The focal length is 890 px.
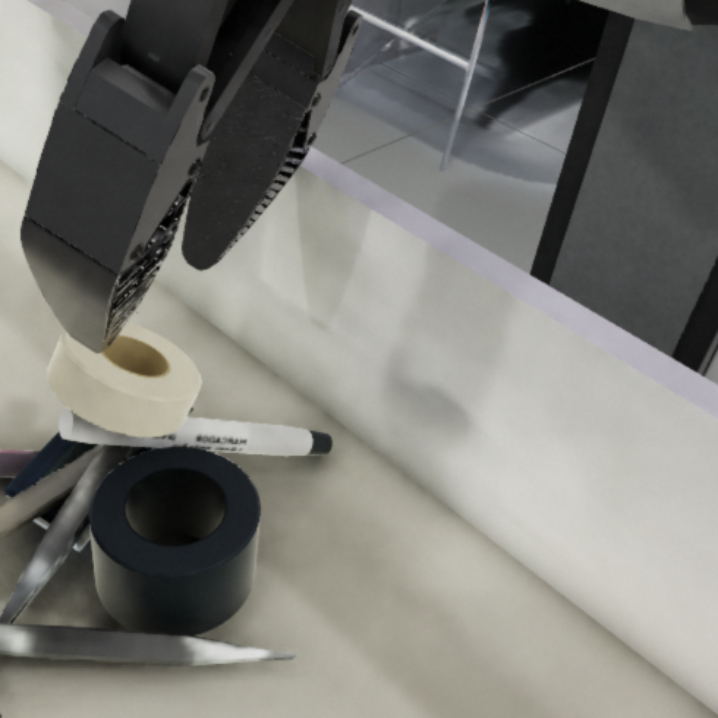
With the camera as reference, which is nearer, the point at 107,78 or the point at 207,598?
the point at 107,78

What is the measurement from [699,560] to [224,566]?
147mm

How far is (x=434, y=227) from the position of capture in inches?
12.28

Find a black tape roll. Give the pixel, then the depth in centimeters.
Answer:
(166, 601), 27.6 centimeters

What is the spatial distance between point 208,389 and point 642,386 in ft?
0.622

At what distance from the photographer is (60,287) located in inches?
8.78

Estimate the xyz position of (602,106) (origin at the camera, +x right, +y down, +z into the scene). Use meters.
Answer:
(0.158, -0.163, 0.577)

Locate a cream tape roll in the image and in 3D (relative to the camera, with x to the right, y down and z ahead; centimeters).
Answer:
[122, 378], at (-7.3, 0.6, 27.8)

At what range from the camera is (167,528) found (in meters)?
0.319

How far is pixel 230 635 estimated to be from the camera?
11.62 inches

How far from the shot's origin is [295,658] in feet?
0.957

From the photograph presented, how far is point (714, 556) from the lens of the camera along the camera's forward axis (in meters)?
0.272

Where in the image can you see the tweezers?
(205, 651)

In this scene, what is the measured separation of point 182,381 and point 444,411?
9.7cm

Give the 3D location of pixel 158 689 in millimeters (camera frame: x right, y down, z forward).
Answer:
(-62, 103, 278)

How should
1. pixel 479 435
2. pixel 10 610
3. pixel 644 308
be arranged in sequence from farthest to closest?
pixel 644 308
pixel 479 435
pixel 10 610

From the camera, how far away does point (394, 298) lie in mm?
325

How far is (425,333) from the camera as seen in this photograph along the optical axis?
32.1cm

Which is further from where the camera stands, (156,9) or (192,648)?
(192,648)

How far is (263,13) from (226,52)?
12mm
